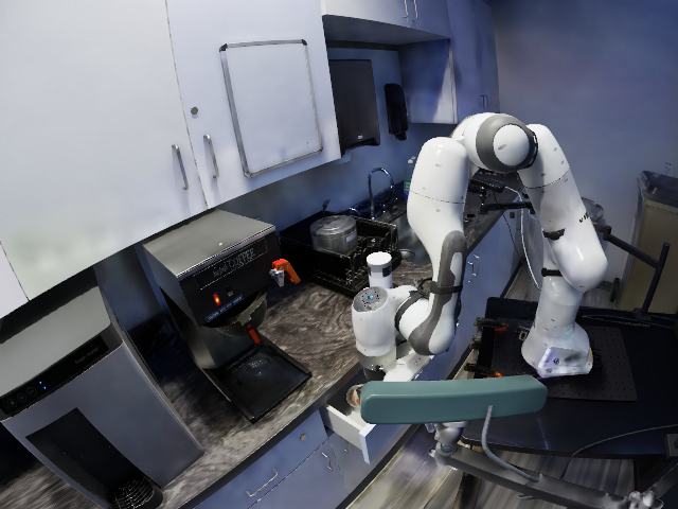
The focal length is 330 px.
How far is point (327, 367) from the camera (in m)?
0.863
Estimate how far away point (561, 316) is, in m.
0.646
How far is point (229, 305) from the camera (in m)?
0.584
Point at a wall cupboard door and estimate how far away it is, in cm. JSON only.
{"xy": [286, 110], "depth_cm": 83.2}
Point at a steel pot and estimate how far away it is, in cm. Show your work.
Location: (331, 233)
Edges: (314, 221), (357, 244)
Size in the image = √((357 - 314)² + (244 - 221)²) = 49 px
Physical size ≈ 17.8 cm
Depth = focal length × physical size / size in the image = 330 × 17.8 / 49 = 119.9 cm
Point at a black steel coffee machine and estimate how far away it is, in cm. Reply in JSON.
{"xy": [204, 271], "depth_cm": 53.1}
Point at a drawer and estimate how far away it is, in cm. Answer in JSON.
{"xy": [224, 497], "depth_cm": 60.0}
